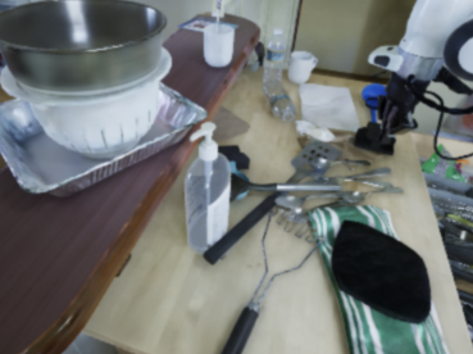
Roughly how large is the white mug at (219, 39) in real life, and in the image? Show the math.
Actual size ≈ 12.3 cm
Edges: (219, 24), (219, 66)
Apparent size = 66 - 24 = 42 px
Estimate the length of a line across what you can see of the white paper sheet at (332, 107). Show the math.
Actual size ≈ 17.5 cm
Edges: (301, 103), (354, 110)
Apparent size = √((354 - 301)² + (110 - 103)²) = 53 px
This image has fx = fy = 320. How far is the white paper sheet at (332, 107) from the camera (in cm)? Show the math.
Distance = focal length · actual size / apparent size = 320 · 17.5 / 53 = 105.7 cm
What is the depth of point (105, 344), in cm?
86.9
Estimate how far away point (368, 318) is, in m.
0.500
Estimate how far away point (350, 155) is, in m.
0.844
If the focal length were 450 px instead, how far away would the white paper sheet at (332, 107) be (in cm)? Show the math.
Distance = focal length · actual size / apparent size = 450 · 17.5 / 53 = 148.6 cm
